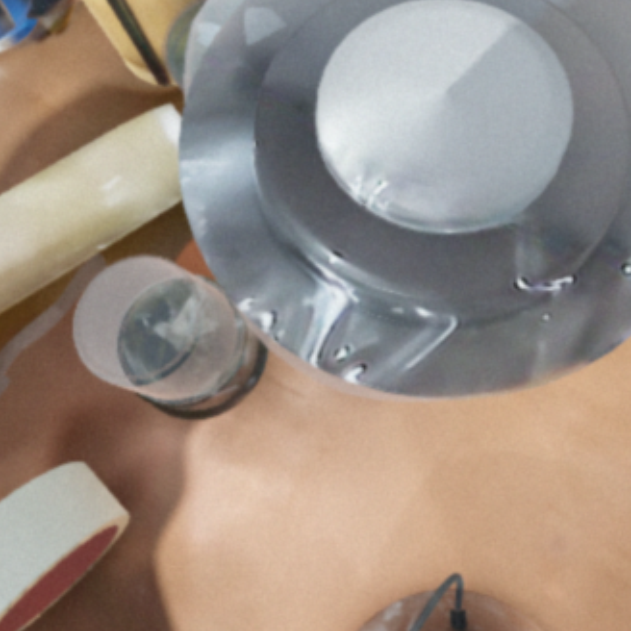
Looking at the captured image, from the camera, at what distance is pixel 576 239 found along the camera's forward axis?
0.121m

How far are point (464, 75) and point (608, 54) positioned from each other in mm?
56

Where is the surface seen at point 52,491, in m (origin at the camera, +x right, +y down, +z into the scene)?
(-0.142, 0.093, 0.307)

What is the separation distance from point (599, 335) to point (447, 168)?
0.054 metres

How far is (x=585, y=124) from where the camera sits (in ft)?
0.420

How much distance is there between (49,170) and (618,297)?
358 millimetres

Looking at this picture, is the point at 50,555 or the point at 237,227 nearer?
the point at 237,227

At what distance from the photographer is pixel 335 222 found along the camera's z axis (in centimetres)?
12.9

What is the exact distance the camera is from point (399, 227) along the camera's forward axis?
0.128 metres

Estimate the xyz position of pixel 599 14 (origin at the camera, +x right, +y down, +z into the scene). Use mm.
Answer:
(82, -88, 141)

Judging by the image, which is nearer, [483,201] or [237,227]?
[483,201]

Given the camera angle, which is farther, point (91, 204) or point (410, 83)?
point (91, 204)

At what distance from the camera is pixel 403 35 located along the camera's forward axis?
12.2cm

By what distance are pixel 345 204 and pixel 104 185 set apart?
0.893 feet

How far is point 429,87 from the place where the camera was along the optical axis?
11.9 centimetres

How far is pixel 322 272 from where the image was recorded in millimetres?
131

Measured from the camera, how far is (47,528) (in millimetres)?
294
